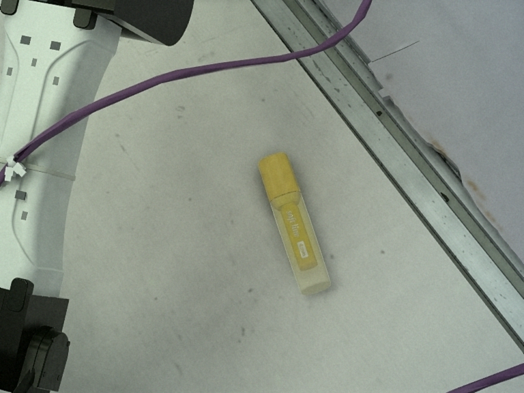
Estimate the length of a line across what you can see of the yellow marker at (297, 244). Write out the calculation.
Real size ≈ 2.5 cm
Edges: (285, 248), (316, 238)
Size in the image = √((316 − 285)² + (248 − 238)²) = 33 px
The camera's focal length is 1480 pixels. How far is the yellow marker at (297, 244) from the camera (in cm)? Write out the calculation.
Distance from the camera = focal length × real size ÷ size in the image = 1480 × 2.5 ÷ 33 = 112.1 cm
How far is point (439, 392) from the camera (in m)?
1.042
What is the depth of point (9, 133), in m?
0.923
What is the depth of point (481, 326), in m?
1.061
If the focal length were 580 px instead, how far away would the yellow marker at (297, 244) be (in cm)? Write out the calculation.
Distance from the camera = focal length × real size ÷ size in the image = 580 × 2.5 ÷ 33 = 43.9 cm
